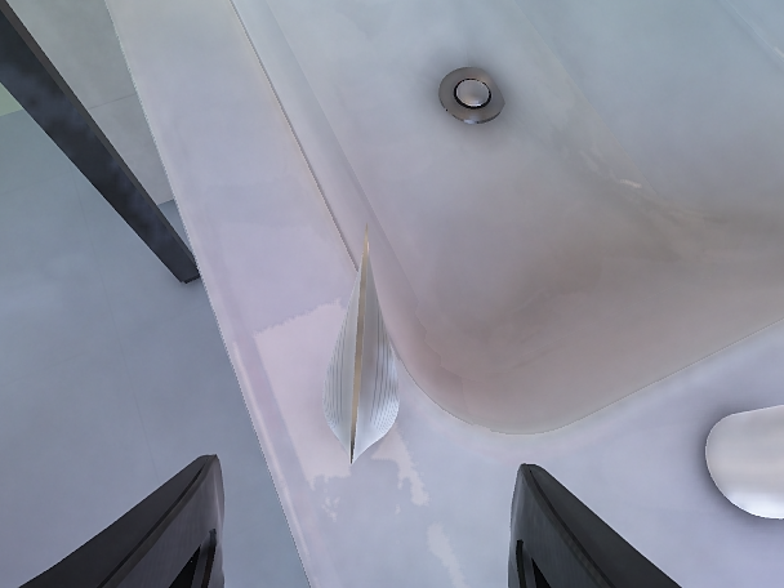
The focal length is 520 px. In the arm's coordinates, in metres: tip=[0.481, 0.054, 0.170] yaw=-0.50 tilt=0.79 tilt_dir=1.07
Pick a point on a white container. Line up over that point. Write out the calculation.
White container: at (357, 344)
Spot straight below the gripper: (363, 486)
Offset right in the image ≈ -0.002 m
Offset up in the image ≈ 0.029 m
Image right, in the arm's axes = (cos(yaw), sin(yaw)) = (cos(-0.50), sin(-0.50)) = (0.878, -0.479)
Image up, in the arm's axes = (-sin(yaw), cos(yaw)) = (0.479, 0.878)
Move = offset right × image right + offset up × image up = -0.002 × (0.878, -0.479) + 0.029 × (0.479, 0.878) = (0.012, 0.026) m
Goal = tip + move = (0.481, 0.054) + (0.012, 0.026) = (0.493, 0.080) m
Length of the move = √(0.012² + 0.026²) = 0.029 m
Lined up before moving (within 0.02 m)? 0.029 ≥ 0.02, so no
